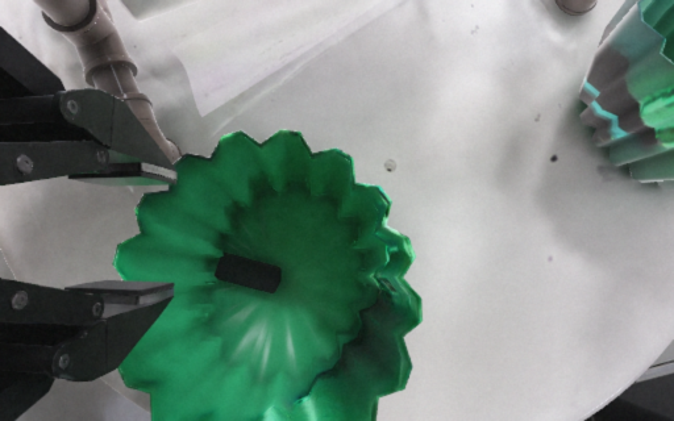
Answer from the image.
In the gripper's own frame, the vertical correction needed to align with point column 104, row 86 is 9.7 cm up.
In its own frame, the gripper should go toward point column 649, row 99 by 24.6 cm to the right and 8.2 cm up.
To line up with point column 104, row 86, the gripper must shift left.
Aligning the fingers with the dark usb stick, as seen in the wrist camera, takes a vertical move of 2.1 cm down.
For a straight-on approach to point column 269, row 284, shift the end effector 0.6 cm to the right and 3.5 cm down.
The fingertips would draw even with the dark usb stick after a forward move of 14.3 cm.
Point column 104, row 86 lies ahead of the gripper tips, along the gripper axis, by 11.1 cm.
